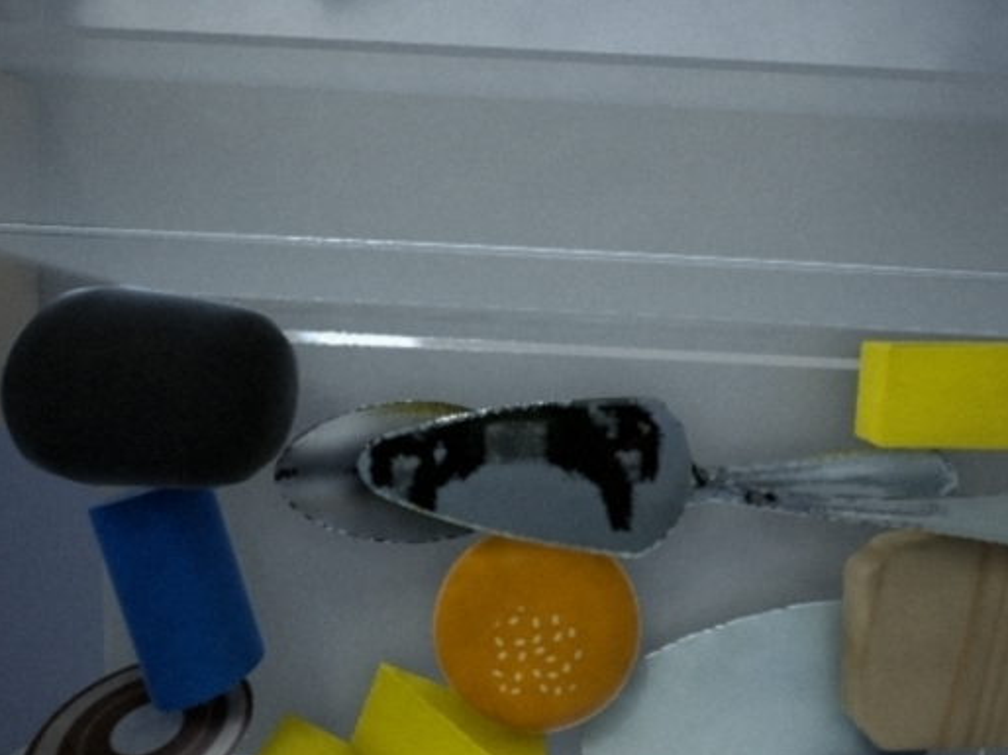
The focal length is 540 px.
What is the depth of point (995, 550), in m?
0.157
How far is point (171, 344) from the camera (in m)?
0.119
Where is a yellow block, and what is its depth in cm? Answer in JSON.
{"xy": [975, 395], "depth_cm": 14.8}
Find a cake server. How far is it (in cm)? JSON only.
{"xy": [530, 469], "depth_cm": 14.9}
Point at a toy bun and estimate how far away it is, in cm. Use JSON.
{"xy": [581, 626], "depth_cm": 15.0}
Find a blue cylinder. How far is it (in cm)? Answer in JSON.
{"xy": [179, 593], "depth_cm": 14.1}
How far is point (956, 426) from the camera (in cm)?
14.9
